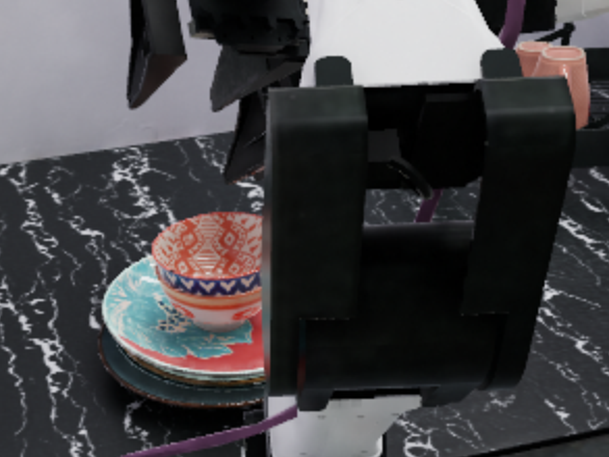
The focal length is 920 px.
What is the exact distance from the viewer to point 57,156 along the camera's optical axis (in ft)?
4.065

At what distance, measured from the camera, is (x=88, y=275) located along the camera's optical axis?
97.3cm

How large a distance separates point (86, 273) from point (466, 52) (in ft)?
2.419

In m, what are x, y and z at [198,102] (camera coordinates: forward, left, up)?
(1.300, 0.149, 0.174)

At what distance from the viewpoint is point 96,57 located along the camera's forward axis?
1211 millimetres

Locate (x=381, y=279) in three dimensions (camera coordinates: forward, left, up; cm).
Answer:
(32.3, -2.6, -1.8)

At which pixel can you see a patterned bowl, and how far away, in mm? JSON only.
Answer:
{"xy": [190, 248], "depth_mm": 848}

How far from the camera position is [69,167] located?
47.66 inches

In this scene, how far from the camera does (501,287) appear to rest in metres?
0.312

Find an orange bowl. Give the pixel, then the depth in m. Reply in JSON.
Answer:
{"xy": [250, 302], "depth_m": 0.780}

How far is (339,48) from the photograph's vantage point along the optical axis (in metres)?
0.302

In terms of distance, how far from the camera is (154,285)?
2.872ft

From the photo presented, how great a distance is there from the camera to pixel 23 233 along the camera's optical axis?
104.9 cm

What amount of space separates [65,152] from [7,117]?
0.310ft

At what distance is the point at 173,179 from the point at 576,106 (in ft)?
1.659

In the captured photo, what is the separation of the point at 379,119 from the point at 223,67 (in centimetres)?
34.7
